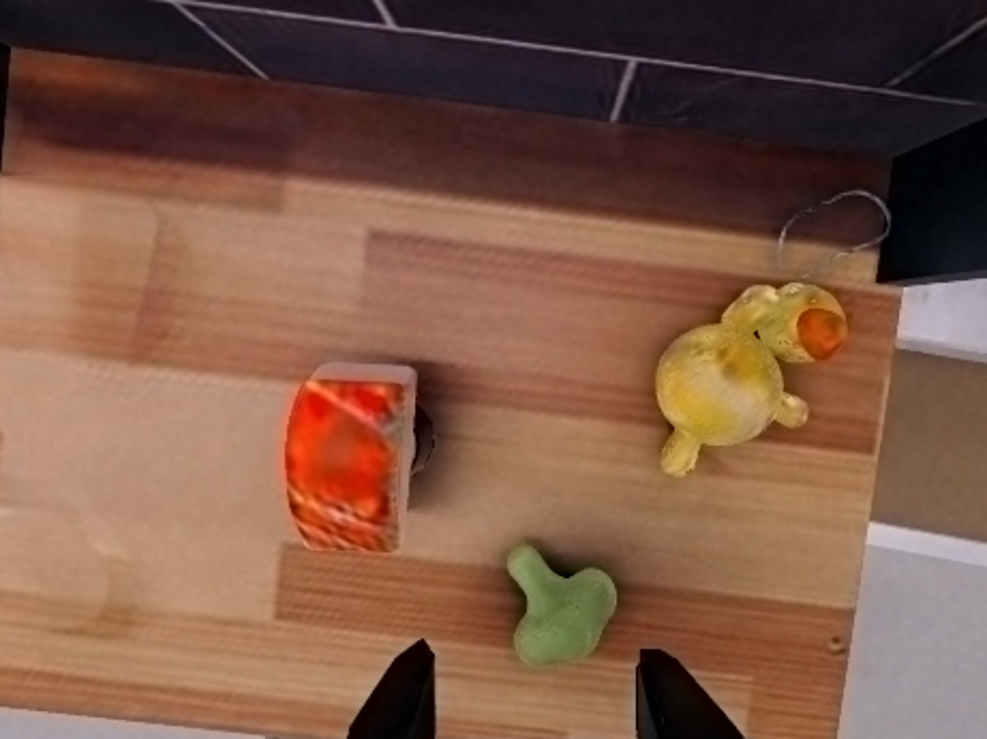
[request] Could you work out the full three-part move from my fingertips to the yellow plush duck at (726,369), in centimeters? Format: JSON Positive means left and up and forward.
[reply] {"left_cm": -5.7, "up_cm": 8.0, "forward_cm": 2.3}
[request] what correction lines the end effector up with the orange salmon sushi at (354,410)? horizontal and vertical
Answer in centimeters. Format: JSON Use signs: + is left and up.
[reply] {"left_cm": 5.1, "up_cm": 7.0}
[request] Work out how far left or right the green broccoli at (564,602) is from the claw. Answer in centimeters. Format: JSON Count left as positive.
[reply] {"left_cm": -0.8}
[request] Is the gripper to the left of the surface at (279,474) in the image? Format: JSON
[reply] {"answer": false}
[request] For alignment with the surface at (981,142), is a rightward move of the end effector required? Format: JSON
[reply] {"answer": true}
